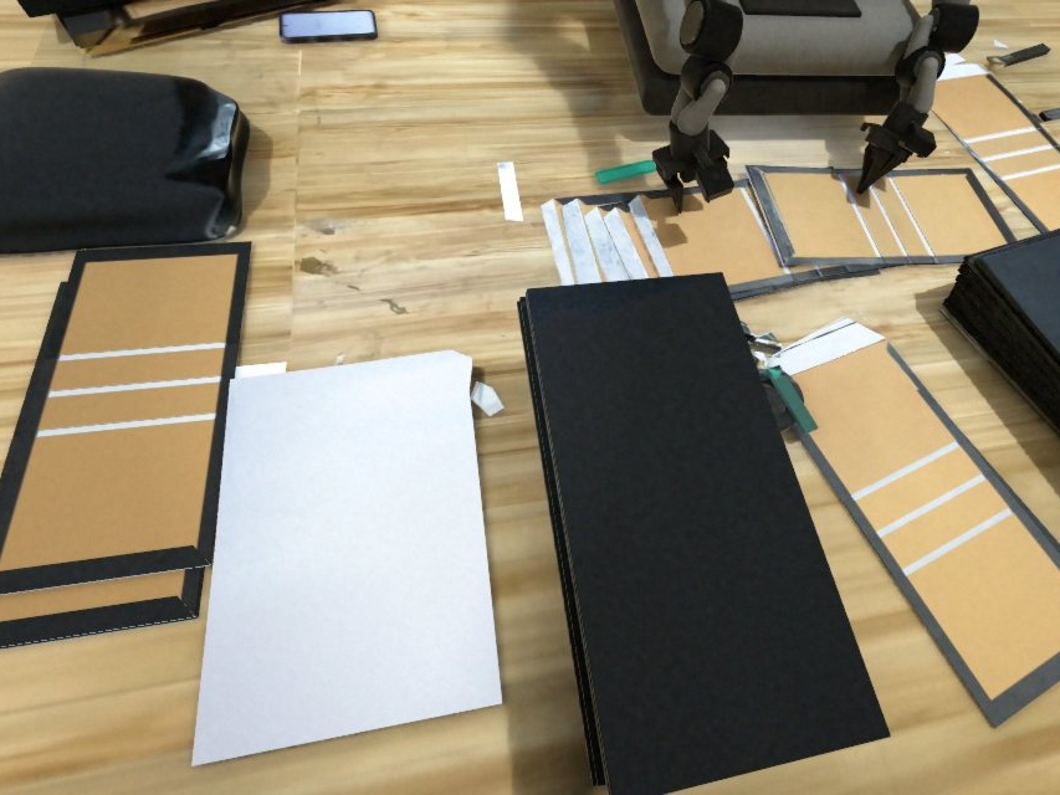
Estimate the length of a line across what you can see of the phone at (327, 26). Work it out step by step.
Actual span ≈ 17.5 cm
Endpoints: (278, 29), (376, 24)
Span in the image = sqrt((376 - 278)^2 + (29 - 24)^2) = 98 px
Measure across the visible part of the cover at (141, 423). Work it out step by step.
Actual span ≈ 23.1 cm
Endpoints: (28, 409), (224, 434)
Span in the image = sqrt((224 - 28)^2 + (434 - 409)^2) = 198 px
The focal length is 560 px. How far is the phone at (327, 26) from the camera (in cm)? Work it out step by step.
Distance from the camera = focal length * actual span / span in the image = 560 * 17.5 / 98 = 100.0 cm
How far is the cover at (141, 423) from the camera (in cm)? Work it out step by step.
Distance from the camera = focal length * actual span / span in the image = 560 * 23.1 / 198 = 65.3 cm
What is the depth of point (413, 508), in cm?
66.2
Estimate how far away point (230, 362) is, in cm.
72.8
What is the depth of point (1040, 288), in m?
0.78
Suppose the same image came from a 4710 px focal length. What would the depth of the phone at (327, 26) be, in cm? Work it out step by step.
Distance from the camera = focal length * actual span / span in the image = 4710 * 17.5 / 98 = 841.1 cm
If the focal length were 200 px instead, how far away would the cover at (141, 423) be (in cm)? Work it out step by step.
Distance from the camera = focal length * actual span / span in the image = 200 * 23.1 / 198 = 23.3 cm
